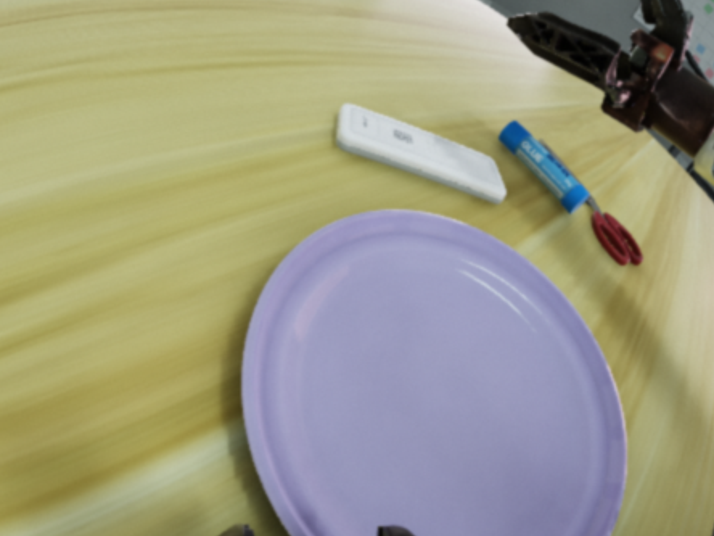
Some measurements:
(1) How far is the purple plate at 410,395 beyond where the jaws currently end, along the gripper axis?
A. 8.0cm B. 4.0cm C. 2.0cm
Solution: A.
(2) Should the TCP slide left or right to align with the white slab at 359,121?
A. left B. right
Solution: B.
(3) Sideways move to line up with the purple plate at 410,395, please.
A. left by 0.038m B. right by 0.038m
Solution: B.
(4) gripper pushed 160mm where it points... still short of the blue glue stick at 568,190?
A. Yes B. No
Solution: A.
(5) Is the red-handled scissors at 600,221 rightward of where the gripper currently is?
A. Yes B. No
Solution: A.
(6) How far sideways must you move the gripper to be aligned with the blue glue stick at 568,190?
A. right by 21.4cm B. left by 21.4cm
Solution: A.
